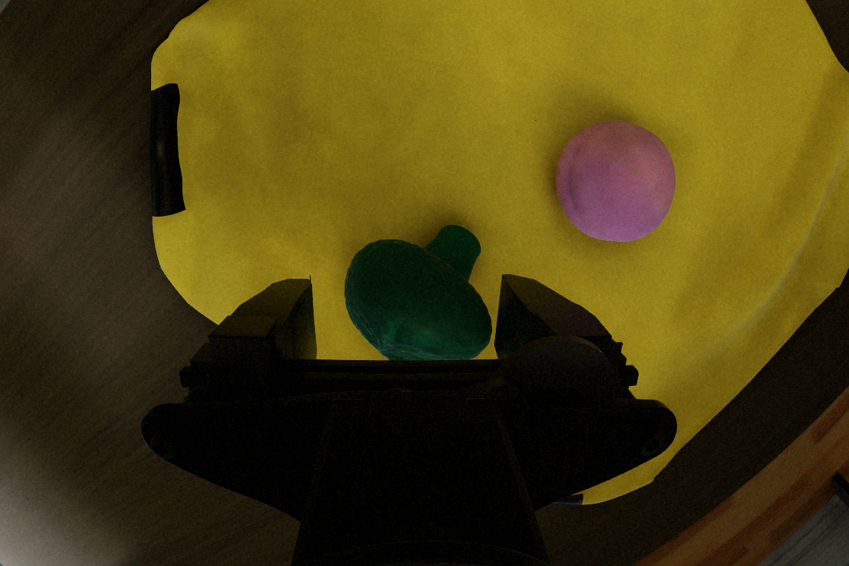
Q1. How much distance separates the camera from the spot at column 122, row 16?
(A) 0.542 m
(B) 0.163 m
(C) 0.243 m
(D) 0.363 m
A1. B

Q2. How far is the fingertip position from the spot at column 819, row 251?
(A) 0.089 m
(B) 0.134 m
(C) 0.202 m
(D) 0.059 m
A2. C

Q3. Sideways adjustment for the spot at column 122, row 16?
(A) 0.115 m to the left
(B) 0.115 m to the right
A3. A

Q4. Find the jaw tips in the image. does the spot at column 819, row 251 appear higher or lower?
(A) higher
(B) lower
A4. A

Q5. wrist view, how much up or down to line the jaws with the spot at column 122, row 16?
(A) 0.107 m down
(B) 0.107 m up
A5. B

